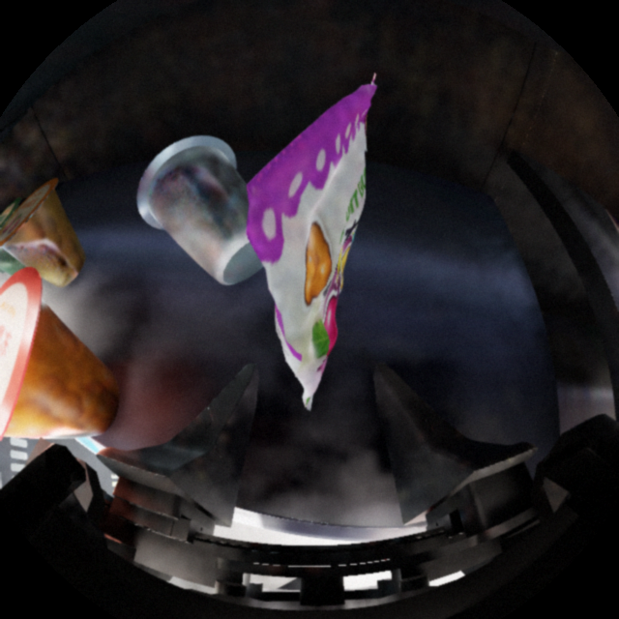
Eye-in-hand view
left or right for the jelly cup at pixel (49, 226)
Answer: Left for the jelly cup at pixel (49, 226).
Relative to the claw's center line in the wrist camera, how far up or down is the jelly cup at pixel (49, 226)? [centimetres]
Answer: Moving 8.4cm up aligns it.
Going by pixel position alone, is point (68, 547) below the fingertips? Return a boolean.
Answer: True.
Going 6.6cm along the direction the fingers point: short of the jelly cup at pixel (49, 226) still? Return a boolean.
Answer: False
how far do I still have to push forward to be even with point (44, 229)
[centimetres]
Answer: About 4.5cm.
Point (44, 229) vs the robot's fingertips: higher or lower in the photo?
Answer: Point (44, 229) is higher in the photo.
